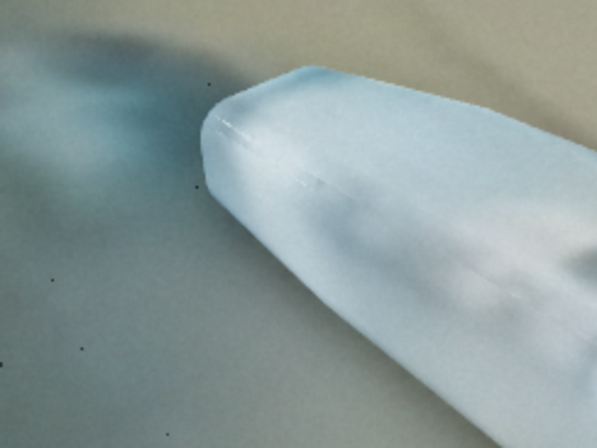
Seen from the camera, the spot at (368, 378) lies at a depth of six inches.
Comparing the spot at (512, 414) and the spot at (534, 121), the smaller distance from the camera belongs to the spot at (512, 414).
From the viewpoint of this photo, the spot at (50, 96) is eight inches away.
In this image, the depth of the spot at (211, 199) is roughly seven inches.
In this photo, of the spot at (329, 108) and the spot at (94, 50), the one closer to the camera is the spot at (329, 108).
